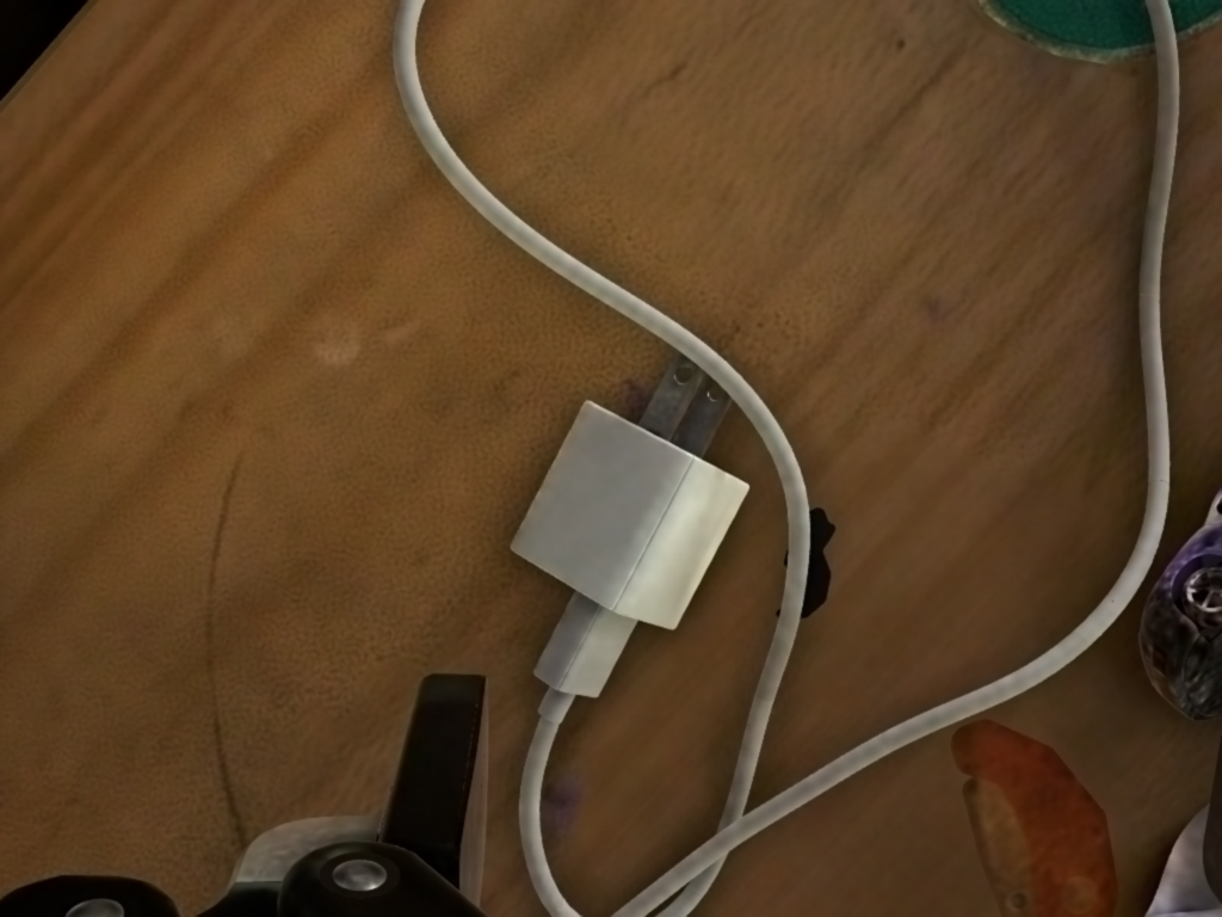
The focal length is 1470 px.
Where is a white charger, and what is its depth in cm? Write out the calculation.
Position in the image: (636, 494)
Endpoints: (537, 495), (700, 581)
Span in pixels = sqrt((700 - 537)**2 + (581 - 495)**2) = 184 px
Physical span ~ 3.2 cm
Distance = focal length * physical span / span in pixels = 1470 * 3.2 / 184 = 25.6 cm
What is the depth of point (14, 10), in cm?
100.8
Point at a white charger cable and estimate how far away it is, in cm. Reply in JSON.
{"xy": [637, 309], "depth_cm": 23.5}
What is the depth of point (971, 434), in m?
0.27
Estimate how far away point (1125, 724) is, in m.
0.28
